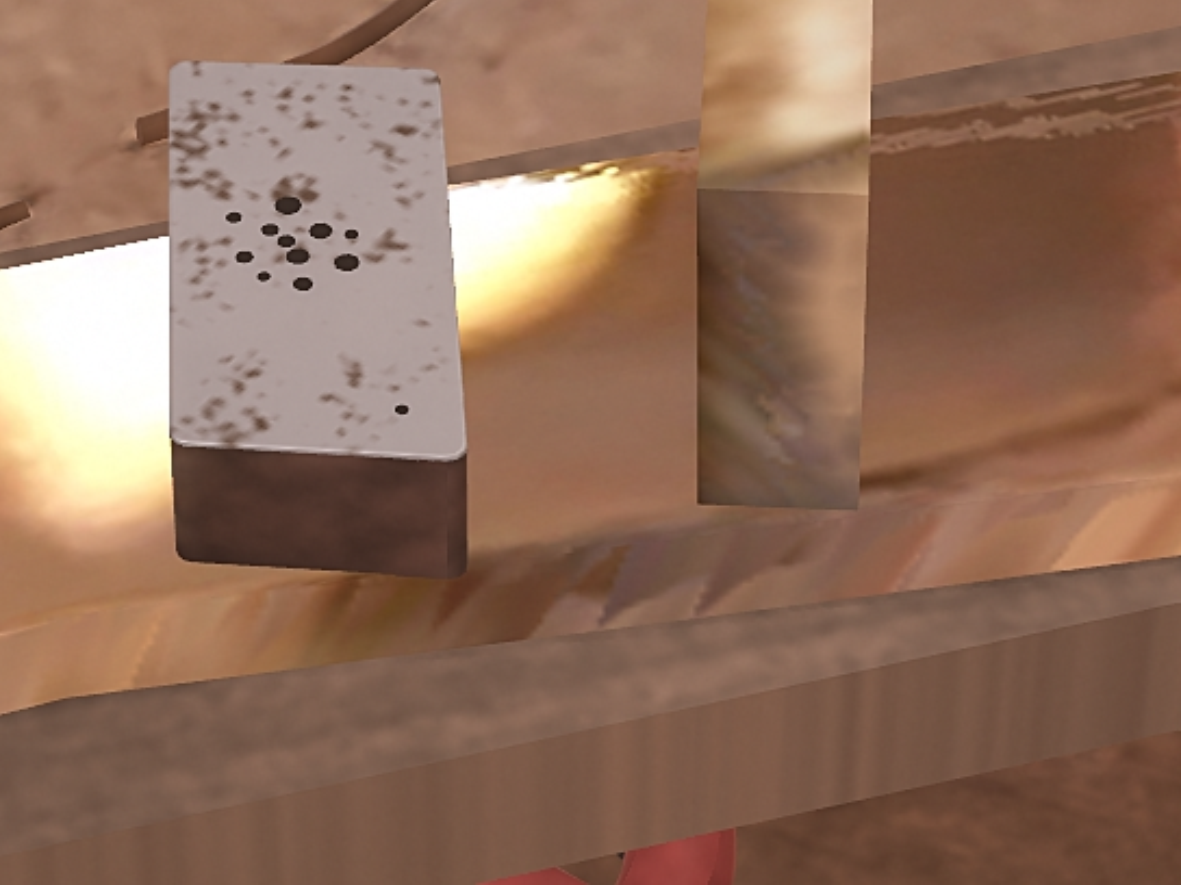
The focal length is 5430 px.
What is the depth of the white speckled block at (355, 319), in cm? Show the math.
Real size ≈ 6.1 cm
Edges: (169, 319), (458, 319)
Size in pixels = 458 - 169 = 289 px
Depth = focal length · real size / size in pixels = 5430 · 6.1 / 289 = 114.6 cm
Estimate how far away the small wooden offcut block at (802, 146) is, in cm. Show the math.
Real size ≈ 3.4 cm
Edges: (699, 144), (870, 148)
Size in pixels = √((870 - 699)² + (148 - 144)²) = 171 px
Depth = focal length · real size / size in pixels = 5430 · 3.4 / 171 = 108.0 cm
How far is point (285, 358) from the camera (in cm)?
114.0
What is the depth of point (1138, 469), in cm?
116.2
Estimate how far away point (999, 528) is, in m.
1.160
